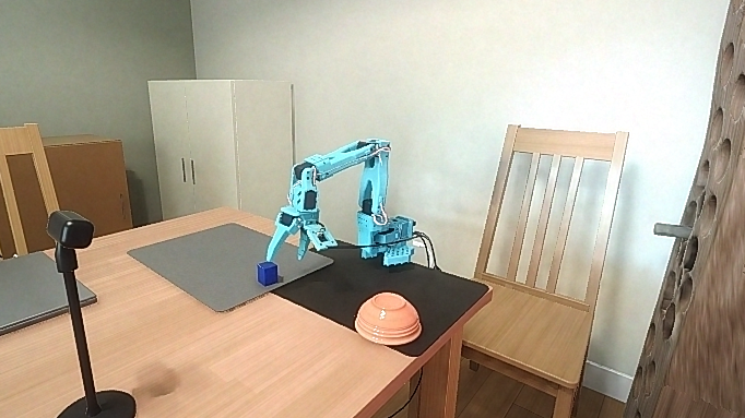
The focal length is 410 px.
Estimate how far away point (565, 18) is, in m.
1.416
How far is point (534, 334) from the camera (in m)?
1.177
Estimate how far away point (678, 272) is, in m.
1.163
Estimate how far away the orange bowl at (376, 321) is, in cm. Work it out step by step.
Physical span ≈ 9.3 cm
Edge pixels: (357, 318), (418, 318)
Span in pixels = 418 - 357 = 61 px
Distance from the camera = focal length · physical span / span in pixels = 410 · 9.3 / 61 = 62.5 cm
